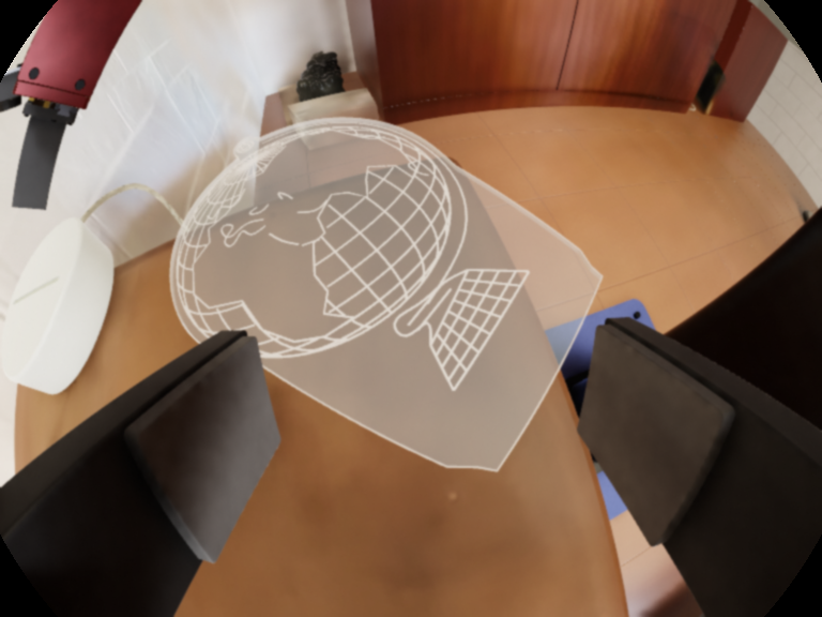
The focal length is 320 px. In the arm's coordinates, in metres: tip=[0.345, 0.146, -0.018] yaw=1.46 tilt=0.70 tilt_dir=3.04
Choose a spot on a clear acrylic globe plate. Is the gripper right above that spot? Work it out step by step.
Clear acrylic globe plate: at (410, 344)
Spot straight below the gripper: (428, 412)
Gap right in the picture ≈ -0.004 m
Gap up in the picture ≈ 0.022 m
Picture right, in the arm's axes = (cos(yaw), sin(yaw)) = (cos(1.46), sin(1.46)) = (0.111, 0.994)
Picture up, in the arm's axes = (-sin(yaw), cos(yaw)) = (-0.994, 0.111)
Move = gap right × picture right + gap up × picture up = -0.004 × (0.111, 0.994) + 0.022 × (-0.994, 0.111) = (-0.022, -0.002) m
Goal = tip + move = (0.345, 0.146) + (-0.022, -0.002) = (0.323, 0.144) m
Distance to move = √((-0.022)² + (-0.002)²) = 0.022 m
Lined up (within 0.02 m)? 0.022 ≥ 0.02, so no
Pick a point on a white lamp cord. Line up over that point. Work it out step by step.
White lamp cord: at (95, 207)
Spot straight below the gripper: (428, 412)
Gap right in the picture ≈ -0.233 m
Gap up in the picture ≈ 0.122 m
Picture right, in the arm's axes = (cos(yaw), sin(yaw)) = (cos(1.46), sin(1.46)) = (0.111, 0.994)
Picture up, in the arm's axes = (-sin(yaw), cos(yaw)) = (-0.994, 0.111)
Move = gap right × picture right + gap up × picture up = -0.233 × (0.111, 0.994) + 0.122 × (-0.994, 0.111) = (-0.147, -0.218) m
Goal = tip + move = (0.345, 0.146) + (-0.147, -0.218) = (0.198, -0.072) m
Distance to move = √((-0.147)² + (-0.218)²) = 0.263 m
Lined up before the move (within 0.02 m)? 0.263 ≥ 0.02, so no
